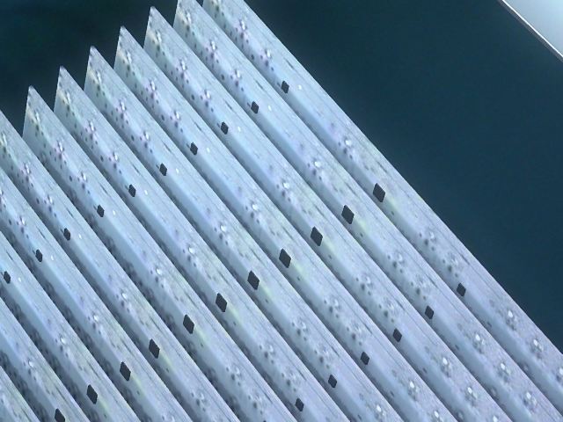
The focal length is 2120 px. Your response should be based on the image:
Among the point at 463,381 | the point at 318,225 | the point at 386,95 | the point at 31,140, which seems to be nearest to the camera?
the point at 463,381

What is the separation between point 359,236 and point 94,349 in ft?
0.464

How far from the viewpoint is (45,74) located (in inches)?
49.73

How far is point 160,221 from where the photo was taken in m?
1.057

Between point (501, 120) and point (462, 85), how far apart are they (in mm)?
34

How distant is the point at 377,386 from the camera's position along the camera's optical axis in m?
1.000

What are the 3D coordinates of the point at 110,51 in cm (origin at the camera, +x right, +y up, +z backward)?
(-10.2, 9.5, -126.3)

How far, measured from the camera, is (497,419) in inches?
37.70

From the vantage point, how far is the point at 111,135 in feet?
3.521

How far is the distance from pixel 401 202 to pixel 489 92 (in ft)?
0.624

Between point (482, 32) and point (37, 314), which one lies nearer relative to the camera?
point (37, 314)

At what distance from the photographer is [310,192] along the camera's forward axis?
3.384 ft

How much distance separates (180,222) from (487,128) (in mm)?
229

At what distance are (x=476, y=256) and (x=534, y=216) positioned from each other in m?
0.039

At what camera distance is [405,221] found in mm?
1034

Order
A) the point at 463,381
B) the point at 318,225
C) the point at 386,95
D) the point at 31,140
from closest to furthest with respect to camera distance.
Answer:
the point at 463,381
the point at 318,225
the point at 31,140
the point at 386,95

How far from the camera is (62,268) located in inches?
41.07

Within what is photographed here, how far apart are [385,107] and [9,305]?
0.867ft

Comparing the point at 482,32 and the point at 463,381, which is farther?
the point at 482,32

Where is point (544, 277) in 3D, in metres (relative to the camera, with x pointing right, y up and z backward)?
(0.141, -0.036, -1.134)

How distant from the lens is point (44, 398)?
3.350 ft

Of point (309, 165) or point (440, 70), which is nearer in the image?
point (309, 165)

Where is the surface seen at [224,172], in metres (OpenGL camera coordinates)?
(-0.028, 0.019, -1.060)
